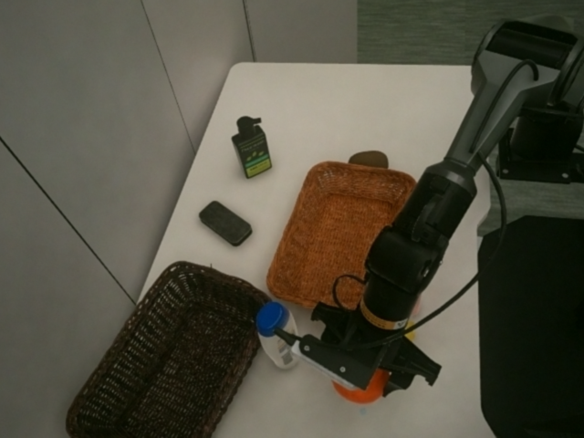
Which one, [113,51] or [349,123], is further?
[349,123]

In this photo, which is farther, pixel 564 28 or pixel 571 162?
pixel 571 162

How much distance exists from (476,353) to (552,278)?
0.644ft

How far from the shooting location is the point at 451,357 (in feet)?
2.412

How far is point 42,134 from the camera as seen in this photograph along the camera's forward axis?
574mm

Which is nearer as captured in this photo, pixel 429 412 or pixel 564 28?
pixel 564 28

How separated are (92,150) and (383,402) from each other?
56.9 cm

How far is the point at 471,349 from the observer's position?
2.423 ft

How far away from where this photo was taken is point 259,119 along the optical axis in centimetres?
88.6

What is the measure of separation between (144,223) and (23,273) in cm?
32.2

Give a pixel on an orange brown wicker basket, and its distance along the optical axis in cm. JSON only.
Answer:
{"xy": [378, 174], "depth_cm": 87.3}

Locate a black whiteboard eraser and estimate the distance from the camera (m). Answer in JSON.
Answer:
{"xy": [238, 230], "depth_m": 0.892}

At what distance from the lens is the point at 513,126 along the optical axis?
6.480 ft

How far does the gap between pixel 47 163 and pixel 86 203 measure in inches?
4.04

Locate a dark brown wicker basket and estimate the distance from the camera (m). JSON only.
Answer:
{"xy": [228, 286], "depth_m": 0.753}

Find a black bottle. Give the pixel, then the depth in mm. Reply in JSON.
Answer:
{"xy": [252, 158], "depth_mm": 943}

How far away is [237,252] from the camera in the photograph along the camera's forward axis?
88.6 centimetres

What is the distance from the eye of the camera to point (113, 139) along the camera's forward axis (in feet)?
2.434

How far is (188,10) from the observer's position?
0.960 metres

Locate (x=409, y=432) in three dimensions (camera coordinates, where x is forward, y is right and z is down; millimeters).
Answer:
(682, 166, 303)

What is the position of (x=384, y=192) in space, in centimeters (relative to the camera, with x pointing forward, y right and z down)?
(89.3, 17.2, -4.9)
